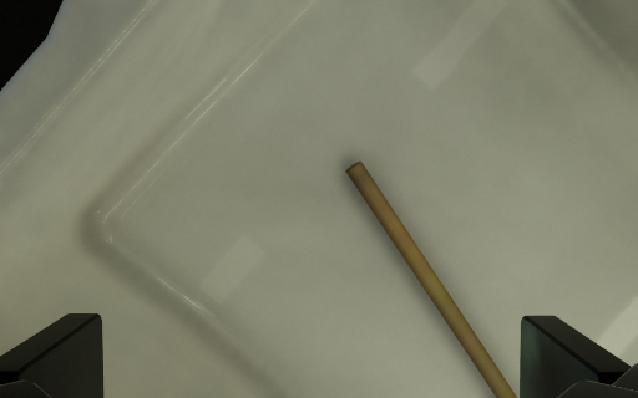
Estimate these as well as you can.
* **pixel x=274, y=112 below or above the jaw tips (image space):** above
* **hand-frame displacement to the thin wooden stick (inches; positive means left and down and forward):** (-3.0, +1.9, +5.3)
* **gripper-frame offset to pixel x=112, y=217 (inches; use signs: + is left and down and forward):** (+3.2, -0.7, +4.6)
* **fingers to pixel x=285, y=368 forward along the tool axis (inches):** 5.1
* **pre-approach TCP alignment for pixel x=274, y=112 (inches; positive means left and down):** (+0.7, -2.4)
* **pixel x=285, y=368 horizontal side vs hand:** left
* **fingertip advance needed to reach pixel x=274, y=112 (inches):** 5.0
